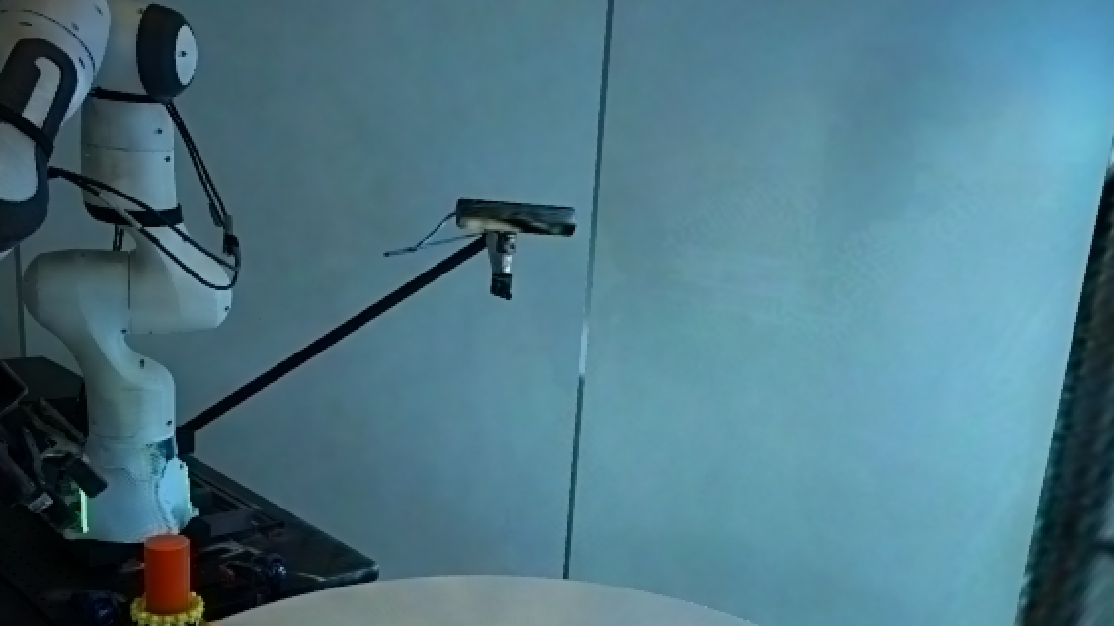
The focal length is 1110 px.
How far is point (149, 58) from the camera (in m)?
1.265
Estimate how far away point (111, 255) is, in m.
1.451
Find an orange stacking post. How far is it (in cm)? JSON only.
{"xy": [160, 551], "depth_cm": 104.2}
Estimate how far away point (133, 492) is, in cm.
150.8
